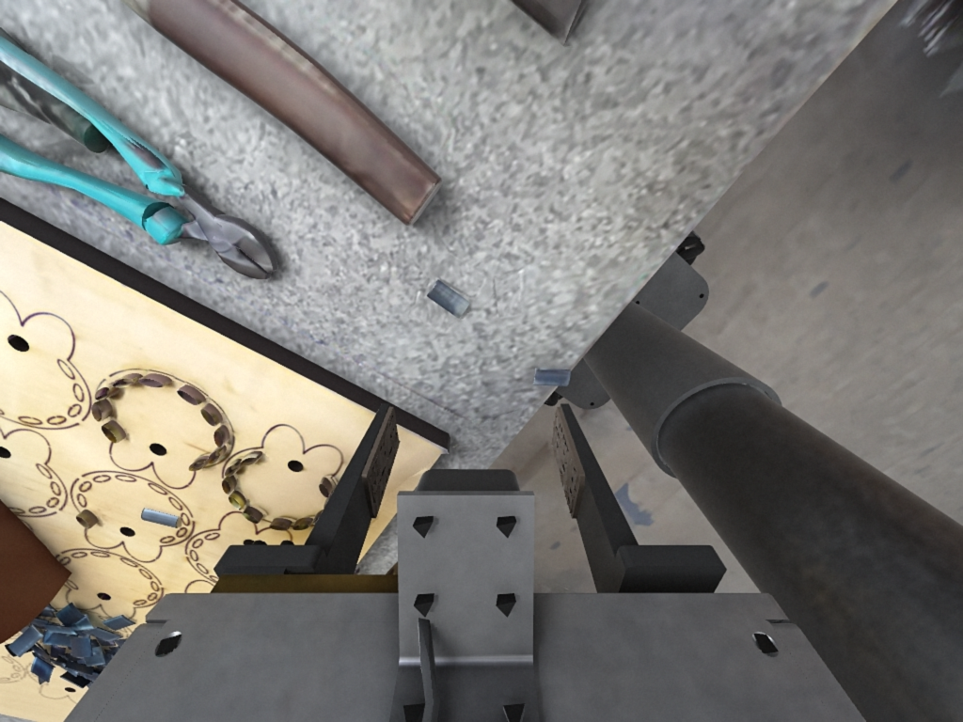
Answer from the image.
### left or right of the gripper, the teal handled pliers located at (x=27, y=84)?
Left, no doubt.

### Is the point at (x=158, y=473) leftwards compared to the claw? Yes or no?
yes

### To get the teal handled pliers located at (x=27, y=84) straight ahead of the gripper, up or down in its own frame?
It's up in the gripper's frame.

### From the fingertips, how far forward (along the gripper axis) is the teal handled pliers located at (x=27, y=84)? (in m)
Approx. 0.058 meters.

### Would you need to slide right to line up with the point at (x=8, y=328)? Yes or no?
no

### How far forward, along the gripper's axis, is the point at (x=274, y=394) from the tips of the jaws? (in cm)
About 4.1 centimeters.

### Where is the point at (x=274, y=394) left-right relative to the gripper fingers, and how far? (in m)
I'd say 0.127 meters left.

